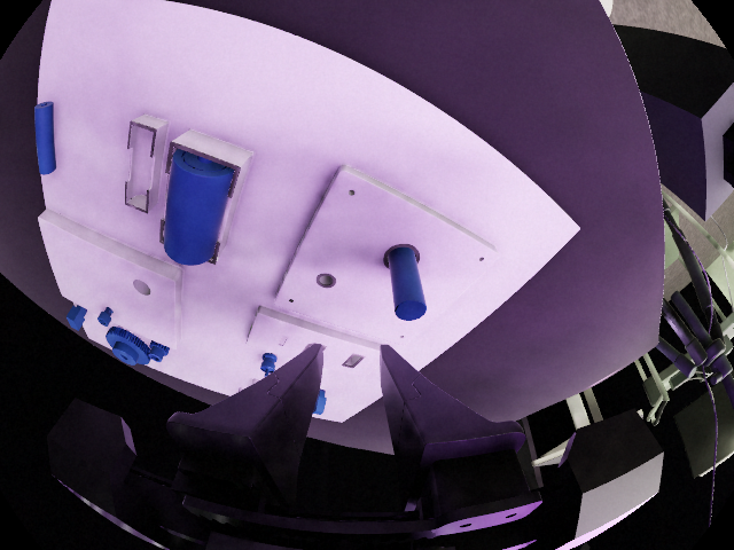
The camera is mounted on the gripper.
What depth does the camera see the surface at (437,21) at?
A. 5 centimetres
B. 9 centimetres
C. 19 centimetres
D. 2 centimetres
B
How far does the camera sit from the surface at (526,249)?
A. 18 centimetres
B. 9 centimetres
A
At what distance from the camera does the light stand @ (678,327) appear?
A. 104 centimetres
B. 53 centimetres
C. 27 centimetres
C
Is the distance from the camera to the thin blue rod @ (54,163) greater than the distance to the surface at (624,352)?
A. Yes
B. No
B
